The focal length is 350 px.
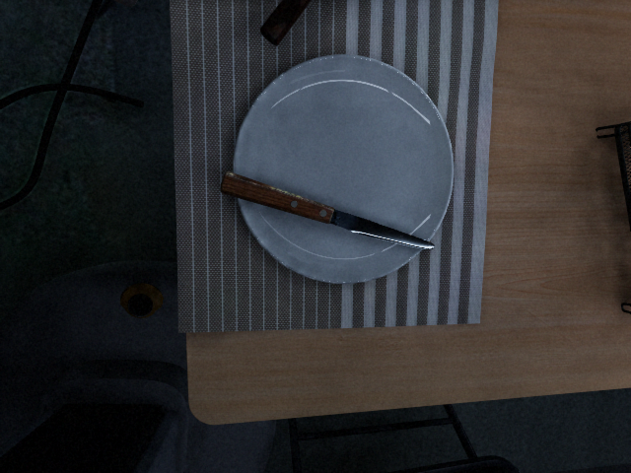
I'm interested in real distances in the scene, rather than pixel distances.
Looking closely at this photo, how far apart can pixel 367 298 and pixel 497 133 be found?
21.1 centimetres

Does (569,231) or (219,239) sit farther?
(569,231)

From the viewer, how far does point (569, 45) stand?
0.357 meters

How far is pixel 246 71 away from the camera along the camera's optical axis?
1.020ft

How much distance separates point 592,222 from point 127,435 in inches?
25.26

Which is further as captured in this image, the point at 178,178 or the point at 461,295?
the point at 461,295

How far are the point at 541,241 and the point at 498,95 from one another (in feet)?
0.522

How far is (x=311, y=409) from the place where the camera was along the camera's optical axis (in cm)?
35.3

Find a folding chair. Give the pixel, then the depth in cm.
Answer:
(501, 464), 62.8 cm

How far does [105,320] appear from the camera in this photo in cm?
63.8

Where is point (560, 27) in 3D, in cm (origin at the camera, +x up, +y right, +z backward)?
(21.0, 24.6, -35.3)

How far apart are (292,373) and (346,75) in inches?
11.24

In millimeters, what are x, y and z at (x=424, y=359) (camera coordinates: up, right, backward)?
(-128, 113, -367)

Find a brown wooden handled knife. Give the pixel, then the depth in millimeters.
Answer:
[248,190], 293 millimeters

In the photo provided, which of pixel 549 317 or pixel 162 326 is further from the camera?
pixel 162 326

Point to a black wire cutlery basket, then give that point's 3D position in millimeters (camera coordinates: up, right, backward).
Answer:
(616, 129), at (104, 293, -343)

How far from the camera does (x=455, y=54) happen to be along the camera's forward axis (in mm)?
337

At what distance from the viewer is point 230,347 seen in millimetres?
335

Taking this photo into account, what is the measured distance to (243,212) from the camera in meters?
0.305

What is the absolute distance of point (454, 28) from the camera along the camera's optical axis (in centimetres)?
33.5

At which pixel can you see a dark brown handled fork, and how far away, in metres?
[294,9], 0.273 metres
